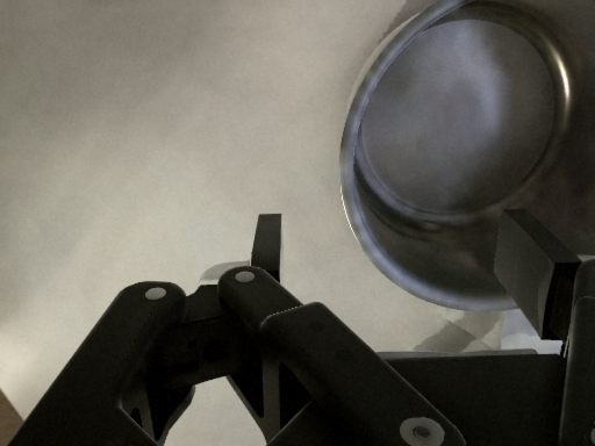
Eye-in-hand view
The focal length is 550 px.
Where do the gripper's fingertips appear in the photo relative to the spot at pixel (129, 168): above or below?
Below.
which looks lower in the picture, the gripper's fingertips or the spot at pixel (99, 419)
The spot at pixel (99, 419).
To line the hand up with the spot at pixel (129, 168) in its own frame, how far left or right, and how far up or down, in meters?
0.122 m to the left and 0.027 m down.
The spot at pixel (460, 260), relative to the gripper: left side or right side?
Right.
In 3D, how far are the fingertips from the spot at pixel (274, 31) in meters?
0.165 m.
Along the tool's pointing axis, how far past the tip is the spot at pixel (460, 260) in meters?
0.114 m.
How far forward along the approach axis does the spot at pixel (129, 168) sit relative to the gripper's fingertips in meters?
0.151 m.
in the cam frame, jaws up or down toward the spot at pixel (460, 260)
Down.
